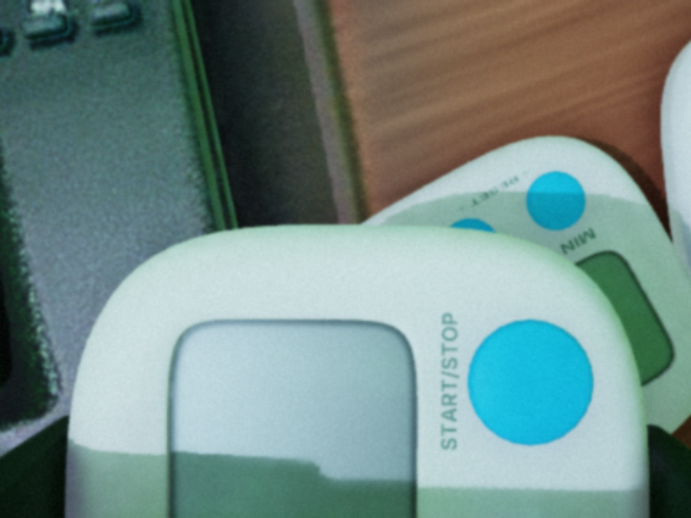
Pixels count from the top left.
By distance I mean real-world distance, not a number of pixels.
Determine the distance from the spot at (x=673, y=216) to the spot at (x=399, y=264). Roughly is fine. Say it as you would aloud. Ten centimetres
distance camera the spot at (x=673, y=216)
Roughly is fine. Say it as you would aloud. Seventeen centimetres
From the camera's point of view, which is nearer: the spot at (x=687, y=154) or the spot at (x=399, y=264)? The spot at (x=399, y=264)
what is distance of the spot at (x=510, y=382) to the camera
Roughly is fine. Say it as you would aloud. Nine centimetres
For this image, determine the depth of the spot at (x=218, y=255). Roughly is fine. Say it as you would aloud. Nine centimetres
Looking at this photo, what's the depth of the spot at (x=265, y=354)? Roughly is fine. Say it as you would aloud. Nine centimetres
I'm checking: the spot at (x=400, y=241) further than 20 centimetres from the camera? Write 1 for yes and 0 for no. 0
